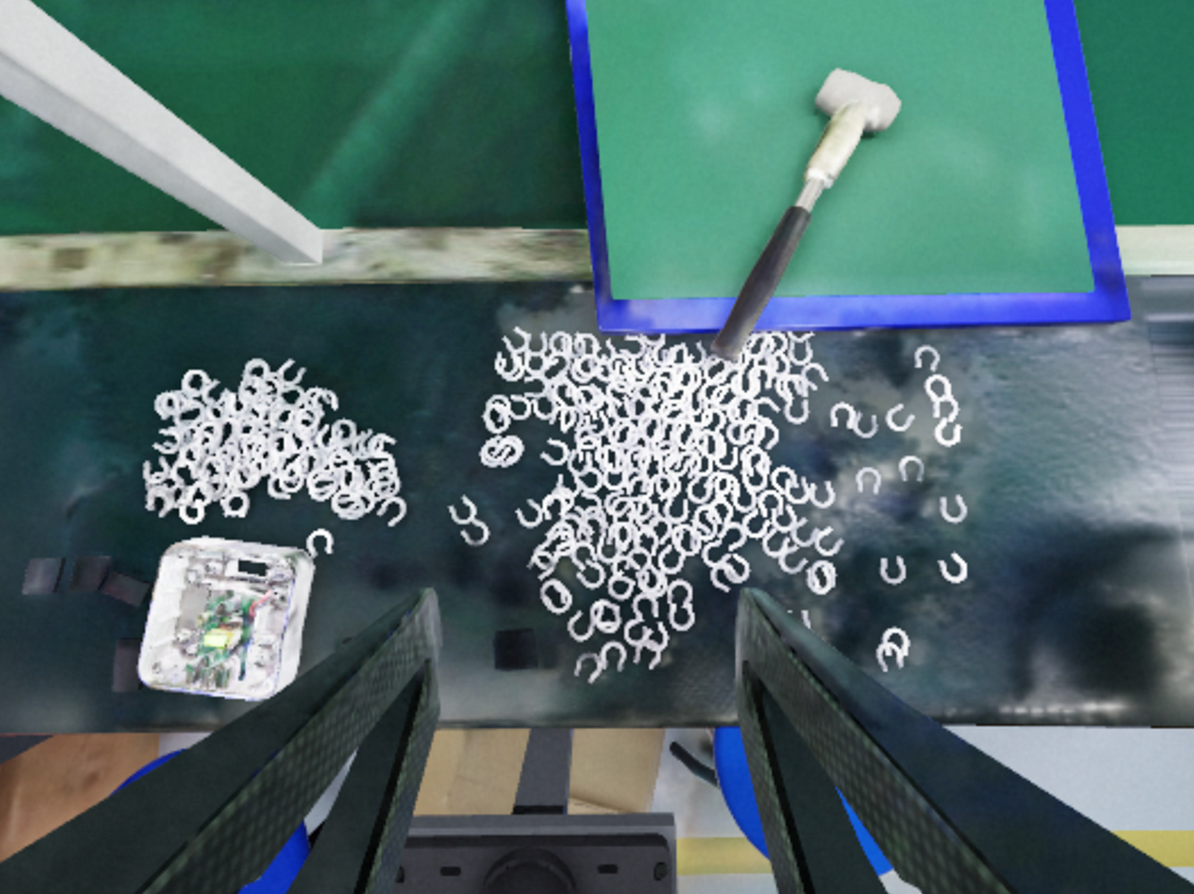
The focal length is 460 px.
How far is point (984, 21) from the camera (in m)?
0.40
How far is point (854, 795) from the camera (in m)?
0.05
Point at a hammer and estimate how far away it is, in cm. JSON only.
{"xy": [861, 110], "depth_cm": 36.0}
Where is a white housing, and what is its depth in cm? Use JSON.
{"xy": [221, 638], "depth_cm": 33.0}
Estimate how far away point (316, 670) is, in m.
0.06
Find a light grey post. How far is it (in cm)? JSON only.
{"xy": [32, 64], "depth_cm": 18.8}
